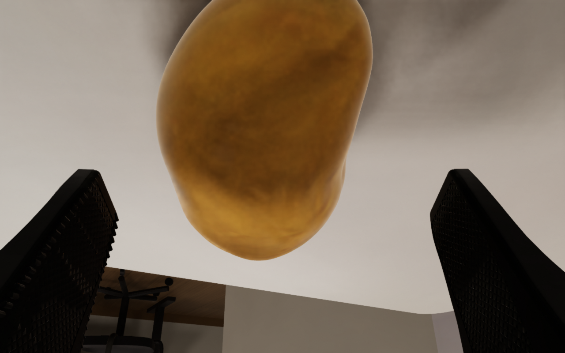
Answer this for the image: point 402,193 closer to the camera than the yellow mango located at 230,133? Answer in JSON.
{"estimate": false}
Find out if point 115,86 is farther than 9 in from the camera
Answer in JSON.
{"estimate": false}
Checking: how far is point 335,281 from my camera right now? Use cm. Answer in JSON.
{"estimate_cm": 39}
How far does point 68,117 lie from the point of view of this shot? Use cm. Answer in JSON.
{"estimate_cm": 17}
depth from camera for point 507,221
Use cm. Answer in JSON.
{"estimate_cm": 10}
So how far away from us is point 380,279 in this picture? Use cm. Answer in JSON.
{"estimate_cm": 38}
